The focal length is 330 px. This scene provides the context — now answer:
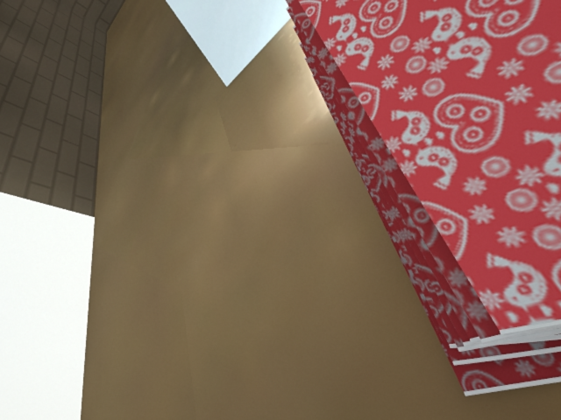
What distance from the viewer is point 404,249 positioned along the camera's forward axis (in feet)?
1.439

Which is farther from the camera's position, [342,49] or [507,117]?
[342,49]

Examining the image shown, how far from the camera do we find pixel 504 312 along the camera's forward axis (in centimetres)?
26.4

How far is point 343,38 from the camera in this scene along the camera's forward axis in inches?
15.93

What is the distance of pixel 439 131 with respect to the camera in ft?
1.036

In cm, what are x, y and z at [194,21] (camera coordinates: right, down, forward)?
(-24.6, -54.1, 93.9)

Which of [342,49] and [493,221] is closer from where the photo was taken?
[493,221]

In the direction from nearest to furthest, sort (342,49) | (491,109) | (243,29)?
(491,109), (342,49), (243,29)

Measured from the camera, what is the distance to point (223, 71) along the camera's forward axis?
1030 mm

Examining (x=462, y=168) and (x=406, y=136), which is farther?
(x=406, y=136)

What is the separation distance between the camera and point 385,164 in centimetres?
37.6

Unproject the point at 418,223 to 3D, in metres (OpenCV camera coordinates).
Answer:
(0.144, 0.014, 0.342)

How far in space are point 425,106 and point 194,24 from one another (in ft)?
2.785

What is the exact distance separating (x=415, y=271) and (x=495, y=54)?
254 millimetres

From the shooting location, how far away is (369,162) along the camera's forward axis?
44.5cm

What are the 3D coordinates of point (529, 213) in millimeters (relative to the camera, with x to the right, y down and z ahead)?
(199, 3, 263)

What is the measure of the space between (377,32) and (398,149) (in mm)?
145

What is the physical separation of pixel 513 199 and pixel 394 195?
130mm

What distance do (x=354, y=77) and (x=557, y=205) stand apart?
0.780ft

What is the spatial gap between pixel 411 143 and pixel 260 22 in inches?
31.08

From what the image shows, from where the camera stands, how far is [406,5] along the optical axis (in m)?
0.357

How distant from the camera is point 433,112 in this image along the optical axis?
322mm

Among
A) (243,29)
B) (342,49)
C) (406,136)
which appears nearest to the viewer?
(406,136)
